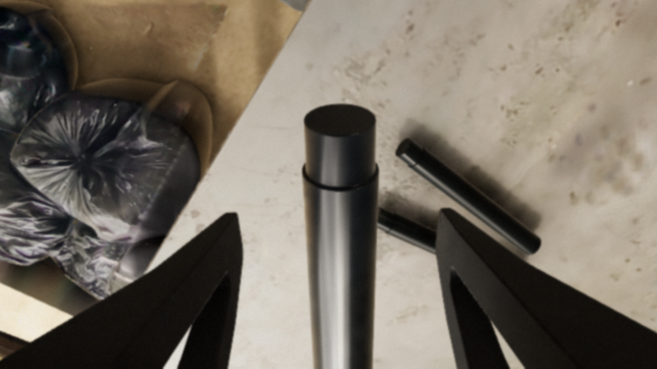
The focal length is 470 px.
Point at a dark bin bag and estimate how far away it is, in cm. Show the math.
Position in the image: (111, 174)
Endpoints: (70, 214), (169, 83)
Apparent size = √((169 − 70)² + (214 − 83)²) = 164 px
Actual size ≈ 34.2 cm
Depth = focal length × actual size ÷ apparent size = 470 × 34.2 ÷ 164 = 98.0 cm
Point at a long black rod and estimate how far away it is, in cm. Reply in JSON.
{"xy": [456, 191], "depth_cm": 33.3}
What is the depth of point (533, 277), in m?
0.076
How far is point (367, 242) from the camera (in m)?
0.108
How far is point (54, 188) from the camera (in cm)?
95.7
